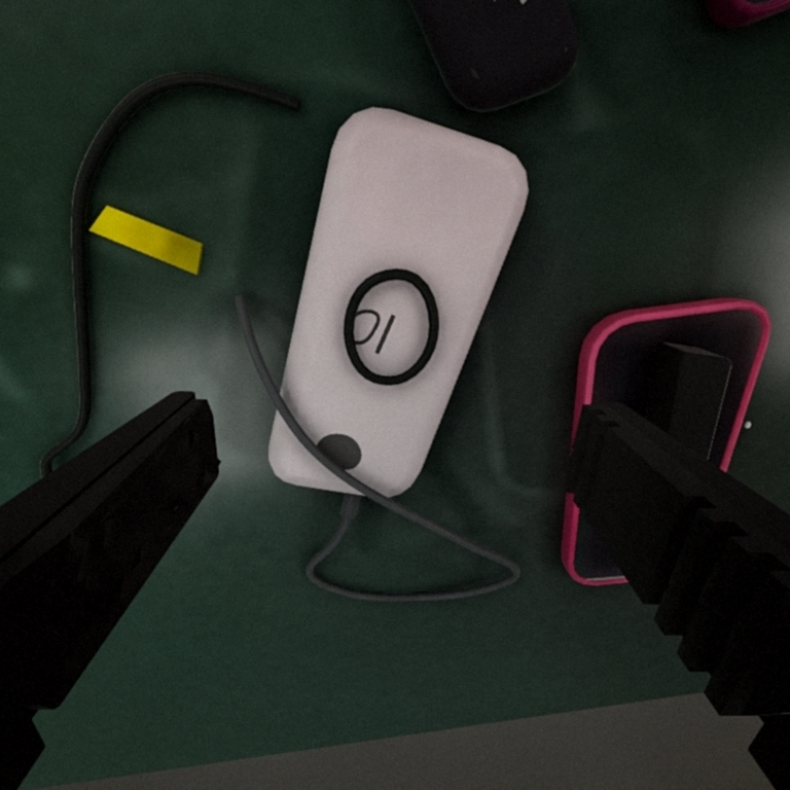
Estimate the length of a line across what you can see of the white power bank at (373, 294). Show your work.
Physical size ≈ 6.9 cm
Edges: (306, 268), (475, 333)
Size in the image = √((475 - 306)² + (333 - 268)²) = 181 px
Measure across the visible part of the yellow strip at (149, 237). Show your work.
Physical size ≈ 1.3 cm
Edges: (143, 252), (155, 224)
Size in the image = √((155 - 143)² + (252 - 224)²) = 30 px
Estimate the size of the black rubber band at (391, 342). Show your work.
Physical size ≈ 4.4 cm
Edges: (391, 268), (391, 385)
Size in the image = 385 - 268 = 117 px
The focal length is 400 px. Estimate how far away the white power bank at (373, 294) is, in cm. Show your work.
Depth = focal length · physical size / size in the image = 400 · 6.9 / 181 = 15.2 cm
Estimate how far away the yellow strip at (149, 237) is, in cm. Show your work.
Depth = focal length · physical size / size in the image = 400 · 1.3 / 30 = 17.3 cm
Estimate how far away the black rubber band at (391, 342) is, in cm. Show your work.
Depth = focal length · physical size / size in the image = 400 · 4.4 / 117 = 15.0 cm
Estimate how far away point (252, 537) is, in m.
0.23
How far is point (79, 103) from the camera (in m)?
0.15
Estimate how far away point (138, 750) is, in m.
0.30
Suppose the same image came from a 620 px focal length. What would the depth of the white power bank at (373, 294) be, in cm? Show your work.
Depth = focal length · physical size / size in the image = 620 · 6.9 / 181 = 23.6 cm
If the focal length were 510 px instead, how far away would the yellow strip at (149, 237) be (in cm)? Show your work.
Depth = focal length · physical size / size in the image = 510 · 1.3 / 30 = 22.1 cm
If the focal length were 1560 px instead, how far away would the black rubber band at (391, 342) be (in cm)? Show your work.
Depth = focal length · physical size / size in the image = 1560 · 4.4 / 117 = 58.7 cm
